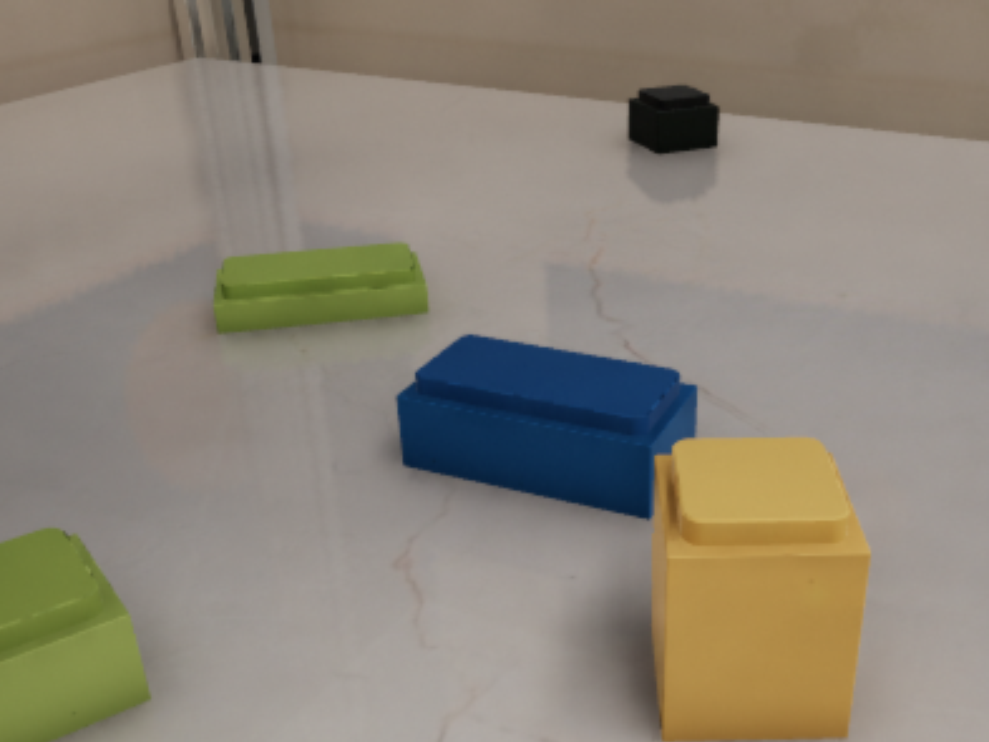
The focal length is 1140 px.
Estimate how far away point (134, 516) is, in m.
0.257
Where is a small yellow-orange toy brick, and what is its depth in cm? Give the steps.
Pixel: (778, 655)
Edges: (761, 437), (761, 738)
Apparent size = 738 − 437 = 301 px
Actual size ≈ 5.1 cm
Distance = focal length × actual size ÷ apparent size = 1140 × 5.1 ÷ 301 = 19.3 cm
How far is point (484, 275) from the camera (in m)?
0.390
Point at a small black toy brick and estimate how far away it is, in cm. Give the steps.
Pixel: (673, 119)
Edges: (629, 119), (719, 119)
Apparent size = 719 − 629 = 90 px
Actual size ≈ 4.3 cm
Distance = focal length × actual size ÷ apparent size = 1140 × 4.3 ÷ 90 = 54.5 cm
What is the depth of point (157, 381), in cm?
31.8
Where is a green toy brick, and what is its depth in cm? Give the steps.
Pixel: (240, 282)
Edges: (214, 296), (422, 275)
Apparent size = √((422 − 214)² + (296 − 275)²) = 209 px
Actual size ≈ 6.3 cm
Distance = focal length × actual size ÷ apparent size = 1140 × 6.3 ÷ 209 = 34.4 cm
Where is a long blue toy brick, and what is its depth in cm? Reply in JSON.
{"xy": [617, 433], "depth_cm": 25.0}
